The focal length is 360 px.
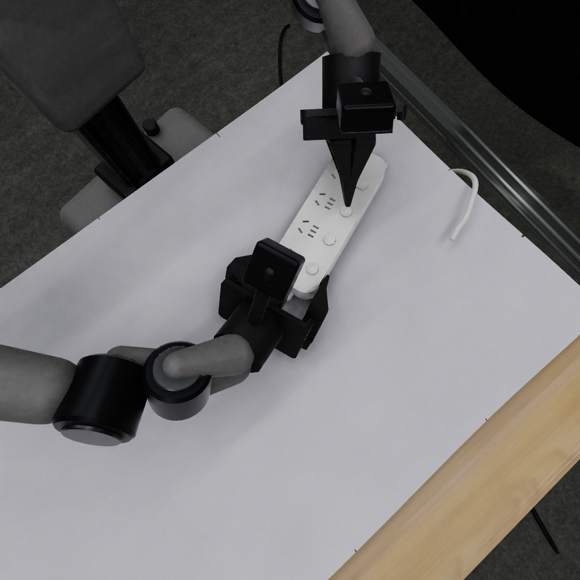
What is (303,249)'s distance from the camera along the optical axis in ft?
1.426

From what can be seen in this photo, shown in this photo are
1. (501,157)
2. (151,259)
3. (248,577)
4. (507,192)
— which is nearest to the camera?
(248,577)

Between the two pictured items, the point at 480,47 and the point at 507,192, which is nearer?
the point at 507,192

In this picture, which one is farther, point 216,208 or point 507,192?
point 507,192

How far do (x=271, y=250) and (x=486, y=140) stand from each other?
1.235m

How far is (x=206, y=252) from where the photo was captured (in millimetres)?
469

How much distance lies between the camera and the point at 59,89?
18.69 inches

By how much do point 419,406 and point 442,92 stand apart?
1249 millimetres

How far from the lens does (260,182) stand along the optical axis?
1.606ft

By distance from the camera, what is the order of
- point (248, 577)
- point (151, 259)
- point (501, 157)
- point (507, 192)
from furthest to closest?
point (501, 157) > point (507, 192) > point (151, 259) > point (248, 577)

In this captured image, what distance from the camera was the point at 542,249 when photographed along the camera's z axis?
3.717ft

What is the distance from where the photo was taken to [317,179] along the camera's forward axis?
1.602 feet

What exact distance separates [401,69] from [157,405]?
4.384 ft

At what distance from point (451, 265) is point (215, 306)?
298mm

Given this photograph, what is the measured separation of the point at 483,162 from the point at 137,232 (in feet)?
3.578

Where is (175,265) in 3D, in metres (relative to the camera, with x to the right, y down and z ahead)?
(-0.146, -0.031, 0.466)

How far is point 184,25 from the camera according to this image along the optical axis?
4.477 feet

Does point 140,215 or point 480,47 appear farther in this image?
point 480,47

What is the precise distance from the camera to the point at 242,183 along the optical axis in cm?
49.0

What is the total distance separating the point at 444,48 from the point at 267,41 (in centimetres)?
64.2

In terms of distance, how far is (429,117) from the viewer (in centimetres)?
120.3

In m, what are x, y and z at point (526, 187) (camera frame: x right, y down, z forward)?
(0.724, -0.315, 1.117)

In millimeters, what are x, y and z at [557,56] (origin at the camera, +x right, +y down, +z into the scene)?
(755, -661, 1032)
